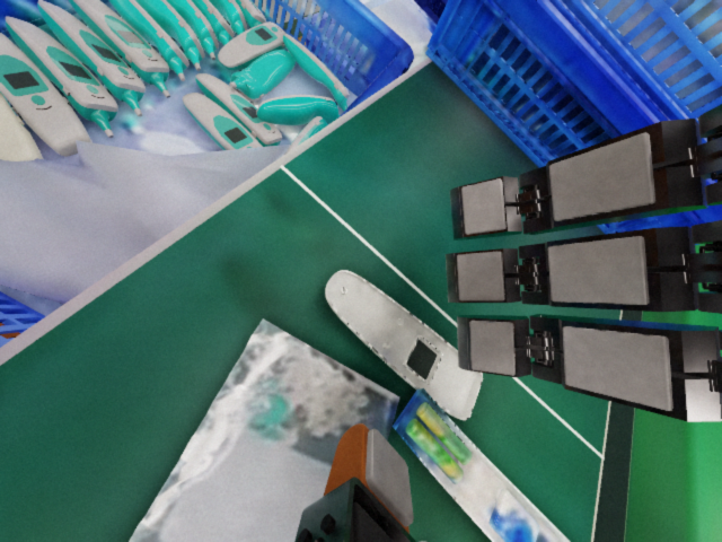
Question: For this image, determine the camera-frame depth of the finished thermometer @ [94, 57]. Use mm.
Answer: 312 mm.

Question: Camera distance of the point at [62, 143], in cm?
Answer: 29 cm.

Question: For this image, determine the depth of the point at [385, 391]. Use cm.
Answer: 18 cm.

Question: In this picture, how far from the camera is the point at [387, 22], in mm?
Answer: 959 mm.

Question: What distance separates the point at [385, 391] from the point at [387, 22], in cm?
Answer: 123 cm.

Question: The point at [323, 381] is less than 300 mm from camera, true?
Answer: Yes.

